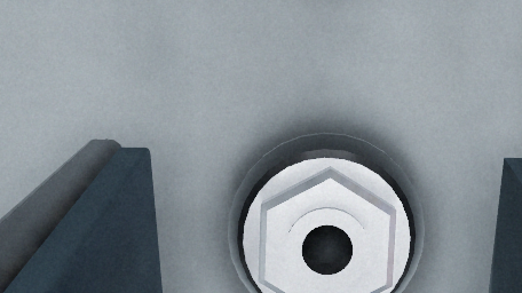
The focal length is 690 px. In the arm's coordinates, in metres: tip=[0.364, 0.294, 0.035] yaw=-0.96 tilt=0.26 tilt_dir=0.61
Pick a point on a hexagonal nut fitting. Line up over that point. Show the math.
Hexagonal nut fitting: at (374, 275)
Where the gripper would land: (325, 213)
Offset right in the picture: about 0.007 m
Offset up in the picture: about -0.009 m
Picture right, in the arm's axes = (cos(yaw), sin(yaw)) = (cos(-0.96), sin(-0.96)) = (0.574, -0.819)
Picture up, in the arm's axes = (-sin(yaw), cos(yaw)) = (0.819, 0.574)
Move = offset right * picture right + offset up * picture up = 0.007 * (0.574, -0.819) + (-0.009) * (0.819, 0.574) = (-0.003, -0.011) m
New position = tip + move = (0.364, 0.294) + (-0.003, -0.011) = (0.361, 0.283) m
Distance to move = sqrt((-0.003)^2 + (-0.011)^2) = 0.011 m
Lined up before the move (within 0.02 m)? 0.011 < 0.02, so yes
